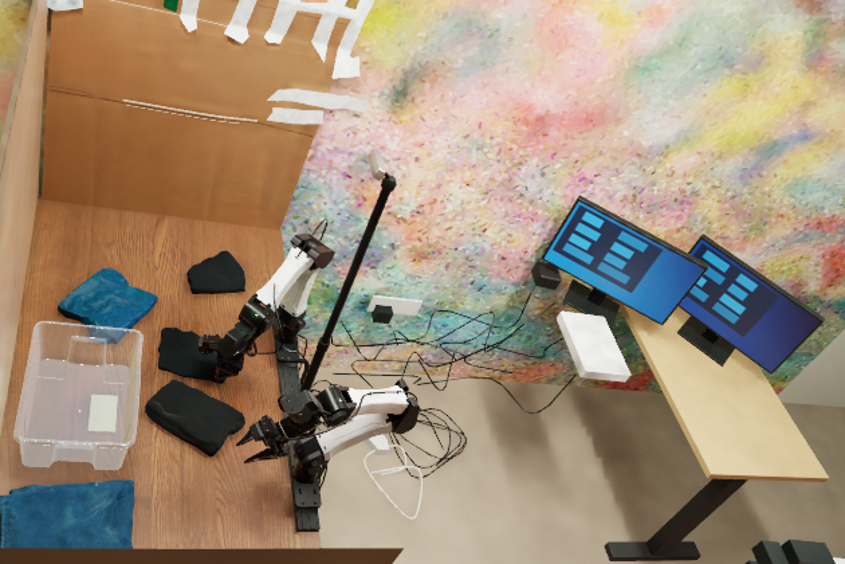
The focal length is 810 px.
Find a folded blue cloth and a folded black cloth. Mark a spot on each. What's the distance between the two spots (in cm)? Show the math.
Folded blue cloth: pixel (86, 305), depth ≈ 237.9 cm
Folded black cloth: pixel (213, 429), depth ≈ 219.9 cm
Difference across the image ≈ 53.2 cm
Depth difference = 237.9 - 219.9 = 18.0 cm
Total distance = sqrt(difference across the image^2 + depth difference^2) = sqrt(53.2^2 + 18.0^2) = 56.2 cm
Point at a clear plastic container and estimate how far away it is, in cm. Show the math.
Pixel: (85, 368)
Opposite edges: (72, 461), (85, 325)
Size in the image = sqrt((85 - 72)^2 + (461 - 325)^2) = 137 px
Physical size ≈ 37.7 cm
Distance from the camera = focal length * physical size / size in the image = 810 * 37.7 / 137 = 222.9 cm
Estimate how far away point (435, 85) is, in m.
2.65
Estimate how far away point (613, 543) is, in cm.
335.8
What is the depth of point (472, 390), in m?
3.78
